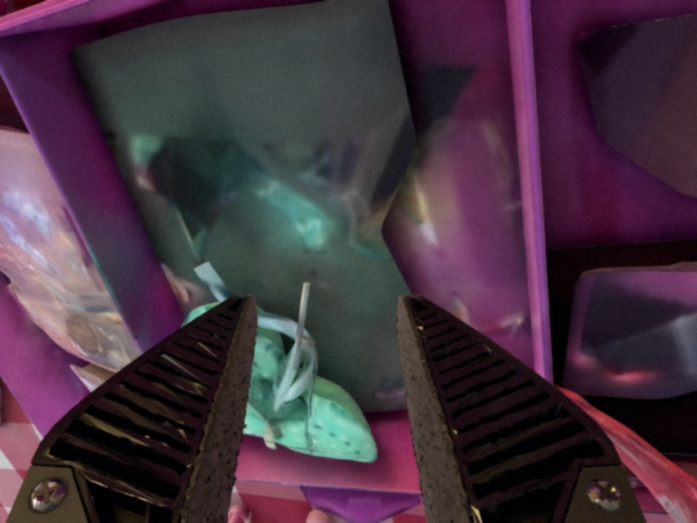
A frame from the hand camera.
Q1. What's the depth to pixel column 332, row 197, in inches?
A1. 6.4

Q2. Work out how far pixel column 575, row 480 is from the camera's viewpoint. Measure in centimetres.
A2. 8.2

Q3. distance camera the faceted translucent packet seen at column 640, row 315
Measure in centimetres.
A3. 13.8

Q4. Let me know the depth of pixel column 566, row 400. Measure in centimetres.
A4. 9.2

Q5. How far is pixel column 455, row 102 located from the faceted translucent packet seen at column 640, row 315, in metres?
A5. 0.077

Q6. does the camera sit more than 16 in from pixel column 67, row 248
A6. nope

